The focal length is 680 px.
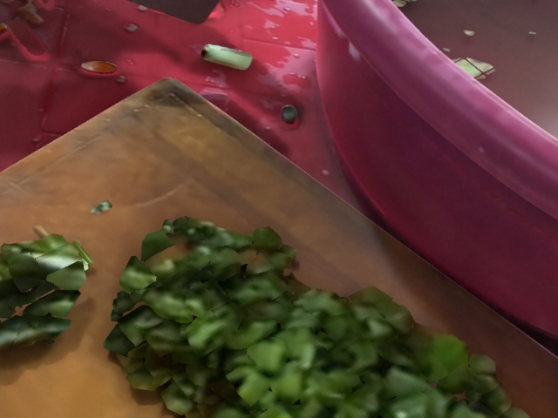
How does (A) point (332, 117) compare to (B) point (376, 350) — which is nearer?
(B) point (376, 350)

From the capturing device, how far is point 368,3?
23.5 centimetres

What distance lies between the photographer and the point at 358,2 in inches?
9.34

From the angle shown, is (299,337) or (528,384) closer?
(299,337)

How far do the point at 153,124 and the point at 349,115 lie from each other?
0.087m

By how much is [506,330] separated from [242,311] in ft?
0.359

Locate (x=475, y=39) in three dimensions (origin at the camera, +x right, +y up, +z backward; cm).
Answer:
(9.7, 8.3, -33.5)

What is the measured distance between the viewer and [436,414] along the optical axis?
217 millimetres

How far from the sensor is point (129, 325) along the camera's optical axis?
8.57 inches

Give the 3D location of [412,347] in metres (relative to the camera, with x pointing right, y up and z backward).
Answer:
(0.047, -0.049, -0.240)

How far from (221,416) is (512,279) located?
137mm

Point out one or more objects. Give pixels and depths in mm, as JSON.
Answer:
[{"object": "vegetable scrap", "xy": [109, 66], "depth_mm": 345}]

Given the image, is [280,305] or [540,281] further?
[540,281]

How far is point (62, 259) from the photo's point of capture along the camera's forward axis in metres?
0.232

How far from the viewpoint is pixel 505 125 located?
210 millimetres

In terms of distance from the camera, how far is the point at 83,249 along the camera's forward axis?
237 millimetres

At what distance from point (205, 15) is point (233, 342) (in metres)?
0.181

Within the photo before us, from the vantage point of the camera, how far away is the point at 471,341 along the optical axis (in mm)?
257
